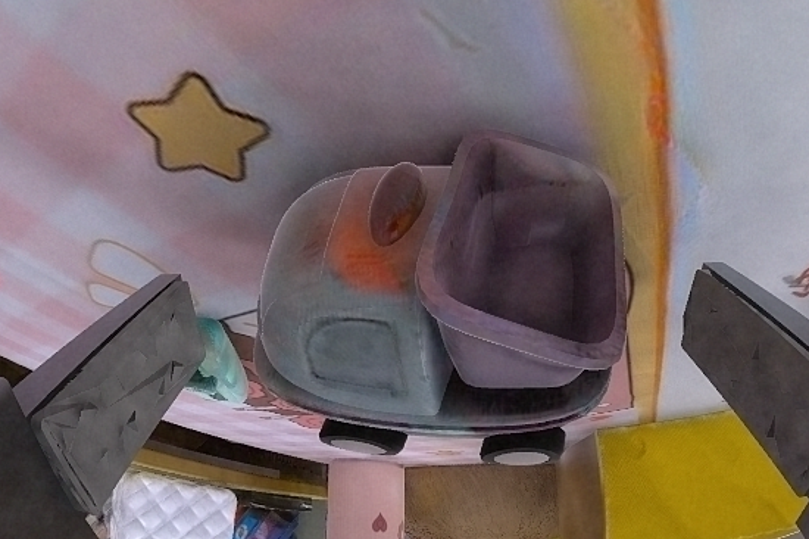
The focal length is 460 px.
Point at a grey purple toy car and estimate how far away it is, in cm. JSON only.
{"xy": [499, 249], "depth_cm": 8.1}
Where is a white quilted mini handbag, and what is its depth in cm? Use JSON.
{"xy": [199, 511], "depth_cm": 34.8}
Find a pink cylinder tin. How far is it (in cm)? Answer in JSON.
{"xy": [374, 538], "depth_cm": 40.9}
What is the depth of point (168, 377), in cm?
6.1
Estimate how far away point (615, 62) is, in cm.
5.9
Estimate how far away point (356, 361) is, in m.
0.063
